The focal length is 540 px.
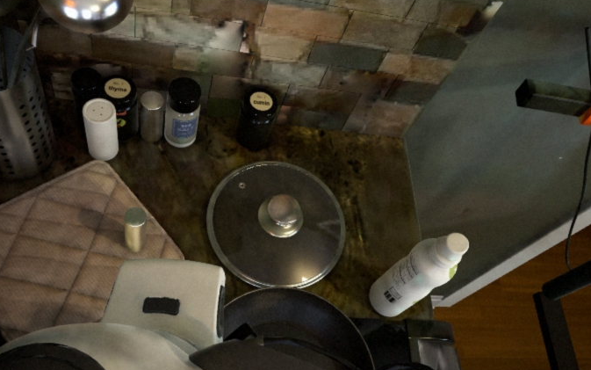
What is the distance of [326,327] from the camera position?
619mm

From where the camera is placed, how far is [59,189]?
2.247ft

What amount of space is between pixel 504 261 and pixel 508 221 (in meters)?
0.232

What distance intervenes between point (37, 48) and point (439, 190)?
0.747 meters

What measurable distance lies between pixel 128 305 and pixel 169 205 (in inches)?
16.28

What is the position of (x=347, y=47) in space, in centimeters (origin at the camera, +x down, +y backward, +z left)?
(-17.6, -68.5, -6.6)

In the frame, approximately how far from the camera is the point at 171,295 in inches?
12.55

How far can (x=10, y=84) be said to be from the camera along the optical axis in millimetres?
609

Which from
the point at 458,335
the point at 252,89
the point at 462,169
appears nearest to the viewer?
the point at 252,89

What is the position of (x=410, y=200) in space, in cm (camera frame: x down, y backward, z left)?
(2.4, -81.8, -17.6)

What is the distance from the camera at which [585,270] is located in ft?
2.705

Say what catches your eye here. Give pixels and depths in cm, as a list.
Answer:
- glass lid (287,228): 70.6 cm
- small shaker (150,121): 71.5 cm
- white bottle (391,293): 66.1 cm
- black spice jar (109,90): 67.7 cm
- white shaker (106,128): 66.6 cm

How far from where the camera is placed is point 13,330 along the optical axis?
59.3 cm

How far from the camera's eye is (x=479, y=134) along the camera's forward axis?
894 millimetres

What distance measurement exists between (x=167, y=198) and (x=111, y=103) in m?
0.143

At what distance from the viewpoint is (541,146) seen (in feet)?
3.060

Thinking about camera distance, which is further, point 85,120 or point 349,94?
point 349,94

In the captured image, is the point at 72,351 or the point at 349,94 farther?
the point at 349,94
